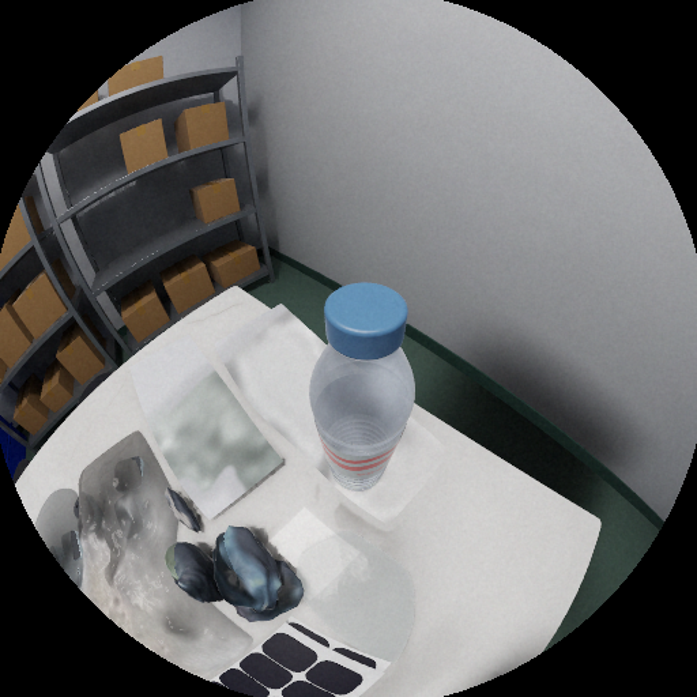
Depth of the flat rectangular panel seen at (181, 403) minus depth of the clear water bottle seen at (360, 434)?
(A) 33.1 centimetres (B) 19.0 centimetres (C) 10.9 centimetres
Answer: (B)
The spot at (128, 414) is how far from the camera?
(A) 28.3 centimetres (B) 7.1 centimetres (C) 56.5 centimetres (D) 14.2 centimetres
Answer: (A)
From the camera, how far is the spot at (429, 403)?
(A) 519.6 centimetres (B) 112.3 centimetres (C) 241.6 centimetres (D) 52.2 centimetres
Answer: (B)
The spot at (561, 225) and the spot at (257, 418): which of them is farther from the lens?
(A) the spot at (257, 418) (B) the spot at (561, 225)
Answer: (B)
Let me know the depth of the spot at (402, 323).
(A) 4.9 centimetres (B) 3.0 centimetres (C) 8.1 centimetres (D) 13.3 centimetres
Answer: (C)
